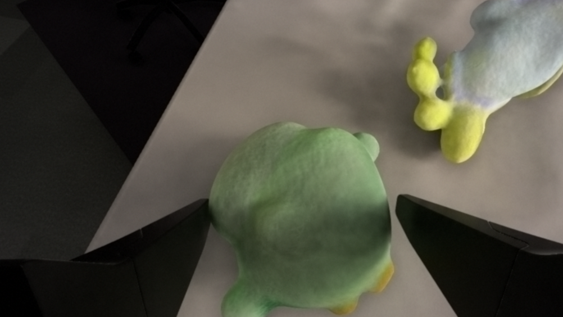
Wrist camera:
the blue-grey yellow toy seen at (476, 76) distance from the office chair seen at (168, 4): 1.388 metres.
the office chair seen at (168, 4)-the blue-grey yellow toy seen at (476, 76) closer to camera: The blue-grey yellow toy.
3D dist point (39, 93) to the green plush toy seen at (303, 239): 1.567 metres.
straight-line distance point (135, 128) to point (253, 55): 1.019 metres.
